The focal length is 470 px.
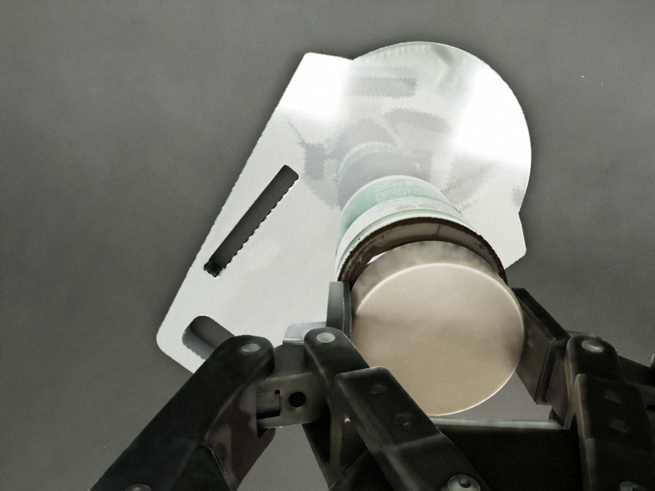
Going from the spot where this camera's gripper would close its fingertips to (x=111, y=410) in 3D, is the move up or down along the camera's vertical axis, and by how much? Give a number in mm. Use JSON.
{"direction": "down", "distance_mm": 110}

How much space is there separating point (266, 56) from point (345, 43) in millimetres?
49

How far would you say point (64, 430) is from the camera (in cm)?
38.0

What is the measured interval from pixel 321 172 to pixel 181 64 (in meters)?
0.109

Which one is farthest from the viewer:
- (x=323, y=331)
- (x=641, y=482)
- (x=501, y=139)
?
(x=501, y=139)

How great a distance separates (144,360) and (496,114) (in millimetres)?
301

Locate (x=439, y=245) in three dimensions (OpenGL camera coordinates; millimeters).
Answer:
(35, 0, -147)

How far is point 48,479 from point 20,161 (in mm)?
269

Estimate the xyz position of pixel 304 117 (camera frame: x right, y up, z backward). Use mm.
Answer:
(-13, 76, -277)

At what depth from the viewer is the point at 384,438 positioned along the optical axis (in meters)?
0.079

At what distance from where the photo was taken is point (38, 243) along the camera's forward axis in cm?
32.9

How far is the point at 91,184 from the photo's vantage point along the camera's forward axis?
0.314 meters

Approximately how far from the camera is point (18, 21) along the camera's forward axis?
284 millimetres

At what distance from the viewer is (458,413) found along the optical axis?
364 mm

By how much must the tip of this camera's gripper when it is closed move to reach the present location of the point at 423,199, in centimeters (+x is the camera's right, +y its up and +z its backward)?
(0.5, 4.0, -2.0)

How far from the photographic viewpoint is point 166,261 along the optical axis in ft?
1.084

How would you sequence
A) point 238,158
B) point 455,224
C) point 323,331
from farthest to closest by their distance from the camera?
1. point 238,158
2. point 455,224
3. point 323,331

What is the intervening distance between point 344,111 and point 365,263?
0.143 m

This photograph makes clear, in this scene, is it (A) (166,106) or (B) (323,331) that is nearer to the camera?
(B) (323,331)

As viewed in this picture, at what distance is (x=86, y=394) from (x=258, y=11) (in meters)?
0.309

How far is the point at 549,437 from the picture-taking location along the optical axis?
0.293 ft

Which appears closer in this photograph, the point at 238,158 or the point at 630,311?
the point at 238,158

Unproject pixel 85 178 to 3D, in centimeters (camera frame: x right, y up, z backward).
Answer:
(-16.2, 4.5, -31.3)

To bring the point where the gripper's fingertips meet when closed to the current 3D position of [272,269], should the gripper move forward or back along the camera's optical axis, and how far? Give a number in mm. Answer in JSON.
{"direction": "forward", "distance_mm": 140}

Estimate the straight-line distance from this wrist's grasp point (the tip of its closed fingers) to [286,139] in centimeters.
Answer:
15.3

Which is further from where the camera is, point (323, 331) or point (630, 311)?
point (630, 311)

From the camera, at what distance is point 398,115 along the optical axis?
0.276m
